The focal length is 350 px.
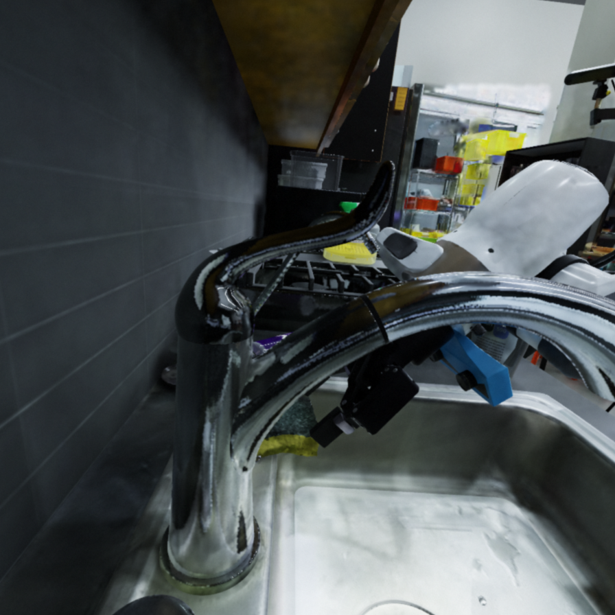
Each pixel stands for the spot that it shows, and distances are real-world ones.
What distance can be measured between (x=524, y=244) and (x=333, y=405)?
0.955ft

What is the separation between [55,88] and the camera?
22.7 cm

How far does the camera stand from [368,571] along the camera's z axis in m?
0.369

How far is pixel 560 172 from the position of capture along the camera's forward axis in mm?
313

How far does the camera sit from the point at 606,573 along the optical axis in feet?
1.227

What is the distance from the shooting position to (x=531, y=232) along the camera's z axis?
0.307m

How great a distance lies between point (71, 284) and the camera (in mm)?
255

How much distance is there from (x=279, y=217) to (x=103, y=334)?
4.014 feet

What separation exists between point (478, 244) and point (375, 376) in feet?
0.491

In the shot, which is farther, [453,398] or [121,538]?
[453,398]

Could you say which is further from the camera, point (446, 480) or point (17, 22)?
point (446, 480)

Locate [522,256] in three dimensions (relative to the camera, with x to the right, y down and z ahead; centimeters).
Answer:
(18.7, -4.4, 31.4)

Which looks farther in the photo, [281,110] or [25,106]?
[281,110]

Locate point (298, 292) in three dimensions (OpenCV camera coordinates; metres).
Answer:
(-0.017, -0.028, 0.672)

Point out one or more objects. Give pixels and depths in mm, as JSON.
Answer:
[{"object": "grate", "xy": [331, 271], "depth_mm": 793}, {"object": "main faucet", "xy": [211, 394], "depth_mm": 184}]

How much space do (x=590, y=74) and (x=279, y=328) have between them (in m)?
1.161

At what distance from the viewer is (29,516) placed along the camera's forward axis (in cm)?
22.4

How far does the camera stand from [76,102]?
0.249 m
